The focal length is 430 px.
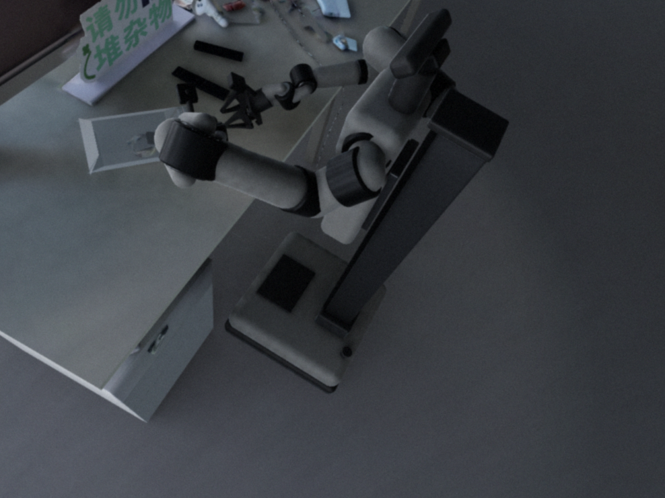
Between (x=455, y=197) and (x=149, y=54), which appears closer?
(x=455, y=197)

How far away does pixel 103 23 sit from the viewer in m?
1.112

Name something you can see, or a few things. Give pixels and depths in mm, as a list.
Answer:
- white game controller (206,5): 1415 mm
- black remote control (205,46): 1358 mm

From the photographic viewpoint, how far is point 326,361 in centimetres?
155.4

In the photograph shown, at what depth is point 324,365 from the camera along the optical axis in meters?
1.545

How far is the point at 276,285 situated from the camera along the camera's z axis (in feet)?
5.372

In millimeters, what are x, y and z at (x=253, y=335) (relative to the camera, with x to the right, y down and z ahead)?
(-285, 310, 1557)

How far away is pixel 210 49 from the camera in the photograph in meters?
1.357

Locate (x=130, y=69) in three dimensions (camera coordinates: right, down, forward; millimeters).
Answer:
(-584, -521, 1257)

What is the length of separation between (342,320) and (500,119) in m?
0.944

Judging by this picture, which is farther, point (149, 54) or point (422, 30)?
point (149, 54)

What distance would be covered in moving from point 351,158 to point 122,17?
87.2cm

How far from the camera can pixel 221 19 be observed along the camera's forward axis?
1412 mm

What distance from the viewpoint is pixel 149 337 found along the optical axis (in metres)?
1.029

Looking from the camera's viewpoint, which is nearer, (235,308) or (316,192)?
(316,192)

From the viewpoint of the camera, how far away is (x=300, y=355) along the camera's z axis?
5.066 ft

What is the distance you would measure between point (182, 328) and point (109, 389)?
0.306 m

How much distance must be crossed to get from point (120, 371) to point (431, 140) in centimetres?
83.8
